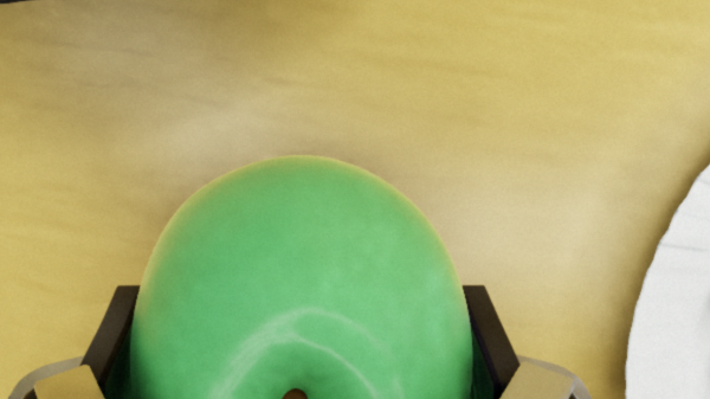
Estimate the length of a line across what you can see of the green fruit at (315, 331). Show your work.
Physical size ≈ 6.8 cm
Edge pixels: (132, 326), (472, 336)
Apparent size = √((472 − 132)² + (336 − 326)²) = 340 px
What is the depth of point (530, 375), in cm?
13.1
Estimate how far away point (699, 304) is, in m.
0.205
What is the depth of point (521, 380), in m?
0.130
